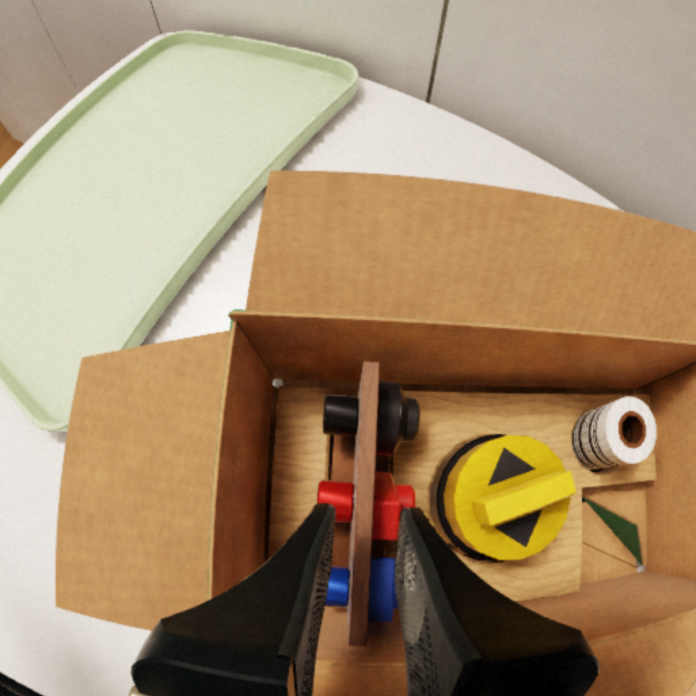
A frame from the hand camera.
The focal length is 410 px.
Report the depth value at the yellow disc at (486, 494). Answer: The camera is 160 millimetres from the yellow disc at (486, 494).
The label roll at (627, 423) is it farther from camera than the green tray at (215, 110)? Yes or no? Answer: no
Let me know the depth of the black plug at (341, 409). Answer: Depth: 173 millimetres.
